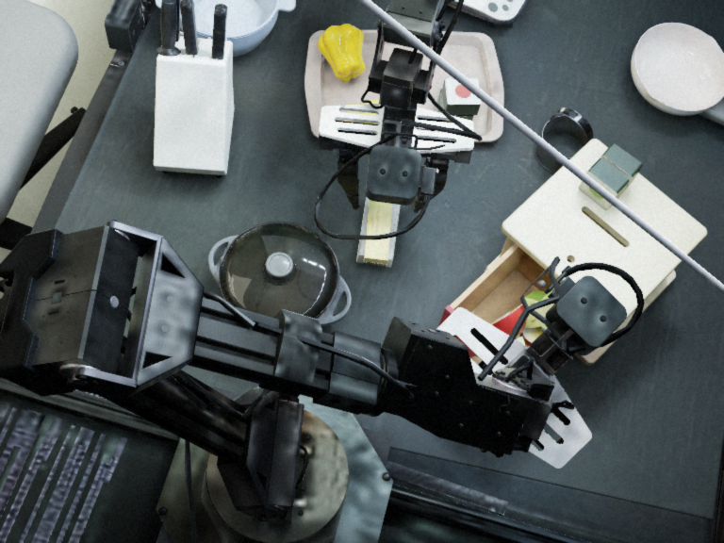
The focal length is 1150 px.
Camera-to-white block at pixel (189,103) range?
116.8cm
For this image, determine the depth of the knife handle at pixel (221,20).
112.6cm
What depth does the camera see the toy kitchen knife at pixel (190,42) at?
114.5cm
